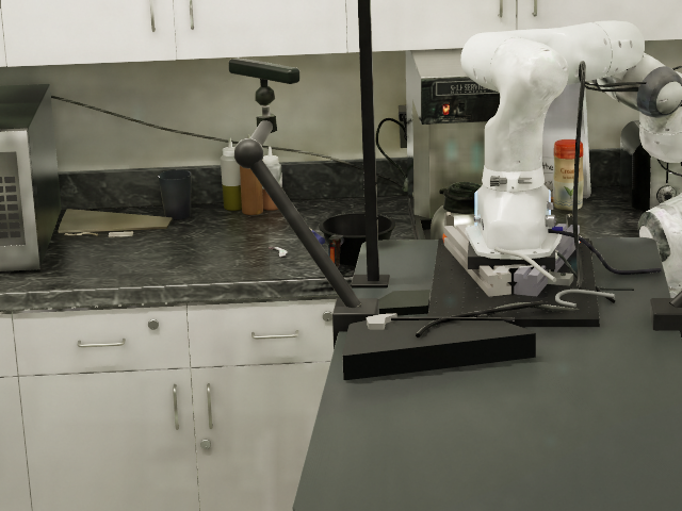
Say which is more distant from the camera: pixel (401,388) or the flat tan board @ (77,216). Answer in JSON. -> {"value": "flat tan board @ (77,216)"}
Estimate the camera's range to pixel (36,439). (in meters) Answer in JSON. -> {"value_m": 3.80}
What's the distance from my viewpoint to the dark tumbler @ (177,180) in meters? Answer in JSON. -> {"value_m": 4.09}
